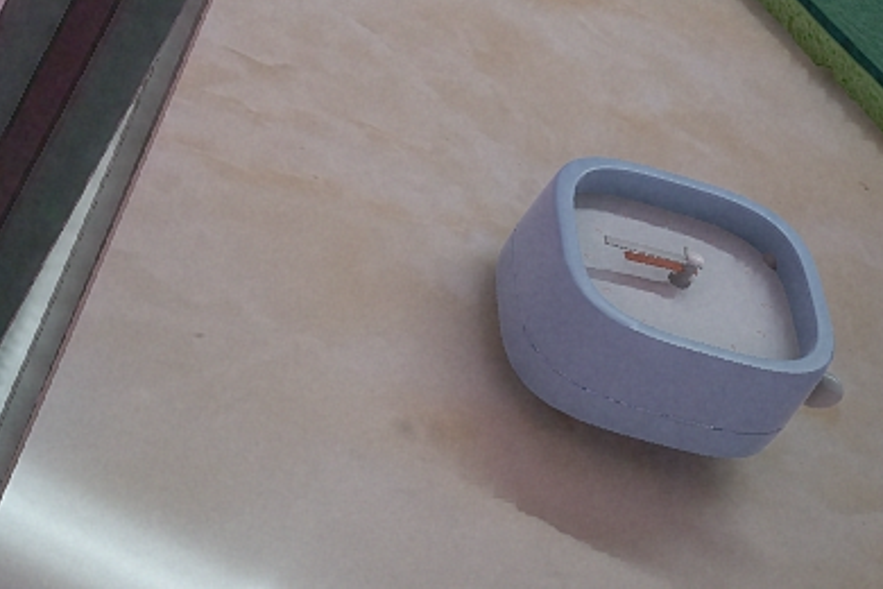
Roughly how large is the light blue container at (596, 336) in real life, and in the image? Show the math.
Actual span: about 10.6 cm
Opposite edges: (496, 260), (833, 356)
Apparent span = sqrt((833 - 496)^2 + (356 - 260)^2) = 350 px
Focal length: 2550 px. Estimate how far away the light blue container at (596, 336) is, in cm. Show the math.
Distance = focal length * actual span / apparent span = 2550 * 10.6 / 350 = 77.2 cm
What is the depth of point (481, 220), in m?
0.822
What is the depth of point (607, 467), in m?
0.753
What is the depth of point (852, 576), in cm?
77.0
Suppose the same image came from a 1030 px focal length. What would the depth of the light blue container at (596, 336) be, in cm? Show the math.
Distance = focal length * actual span / apparent span = 1030 * 10.6 / 350 = 31.2 cm
